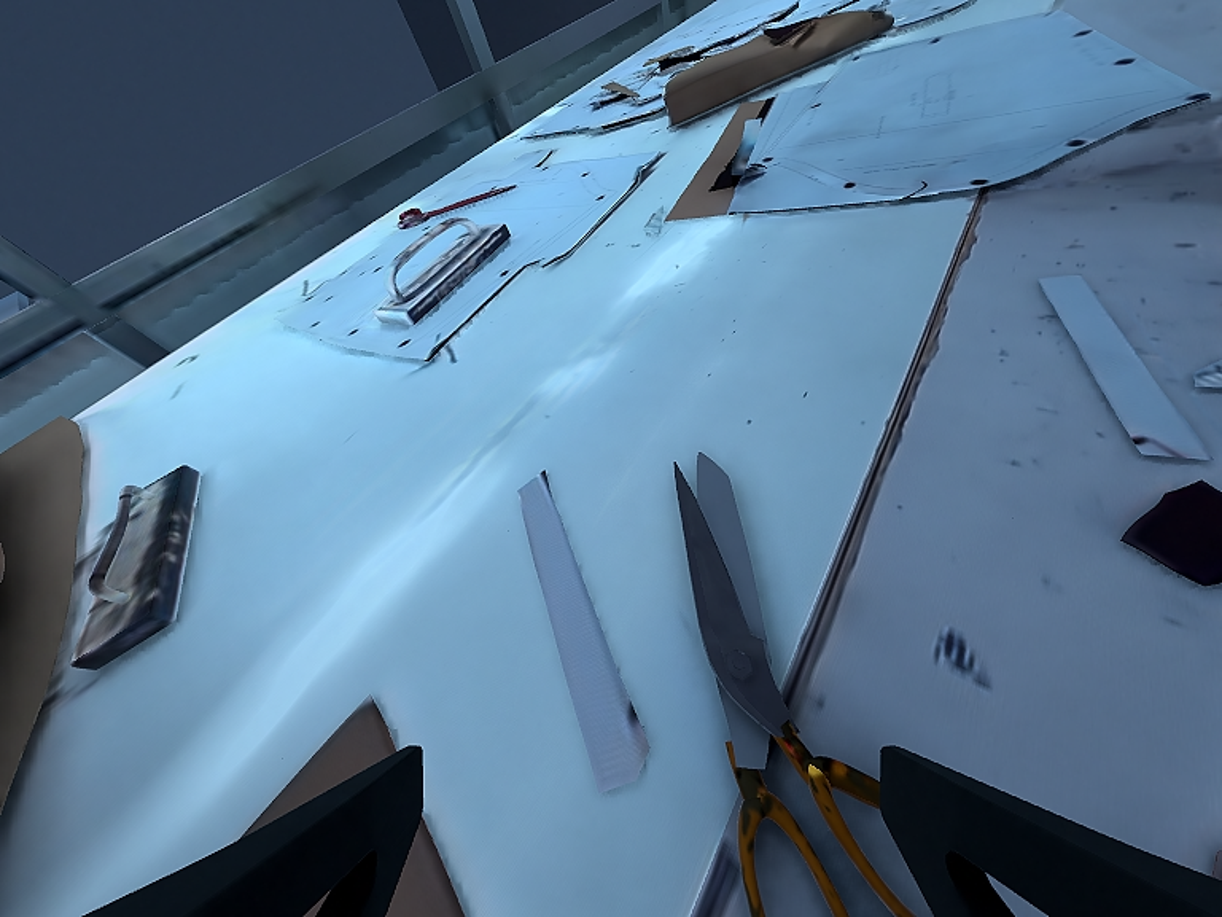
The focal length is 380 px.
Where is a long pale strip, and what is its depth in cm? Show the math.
Location: (567, 596)
Edge pixels: (538, 474), (628, 783)
Apparent size = sqrt((628 - 538)^2 + (783 - 474)^2) = 322 px
Physical size ≈ 21.2 cm
Distance from the camera = focal length * physical size / apparent size = 380 * 21.2 / 322 = 25.0 cm
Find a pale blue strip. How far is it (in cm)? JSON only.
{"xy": [1141, 398], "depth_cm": 23.7}
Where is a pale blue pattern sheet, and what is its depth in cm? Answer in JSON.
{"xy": [993, 128], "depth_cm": 47.2}
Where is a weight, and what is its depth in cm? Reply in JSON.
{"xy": [145, 591], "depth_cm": 34.6}
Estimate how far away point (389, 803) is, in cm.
6.3
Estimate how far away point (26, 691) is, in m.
0.327
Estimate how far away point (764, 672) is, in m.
0.192
